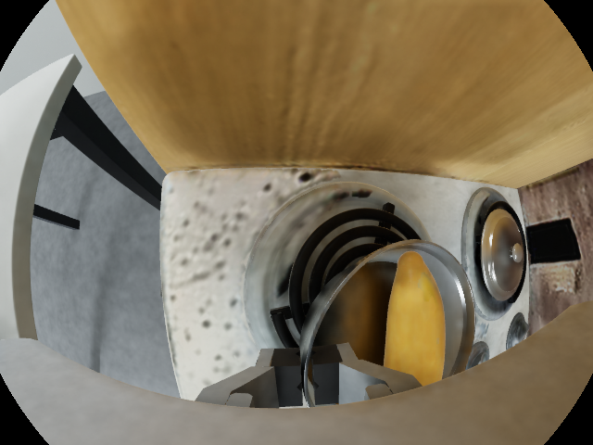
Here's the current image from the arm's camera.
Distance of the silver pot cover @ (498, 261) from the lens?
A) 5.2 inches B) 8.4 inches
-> A
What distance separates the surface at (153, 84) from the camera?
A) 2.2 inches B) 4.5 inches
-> A
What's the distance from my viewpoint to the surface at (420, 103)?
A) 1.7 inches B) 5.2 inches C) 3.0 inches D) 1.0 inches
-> C
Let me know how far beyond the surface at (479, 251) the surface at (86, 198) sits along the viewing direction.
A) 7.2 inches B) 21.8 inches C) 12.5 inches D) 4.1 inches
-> B
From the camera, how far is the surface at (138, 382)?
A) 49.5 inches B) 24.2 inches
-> B
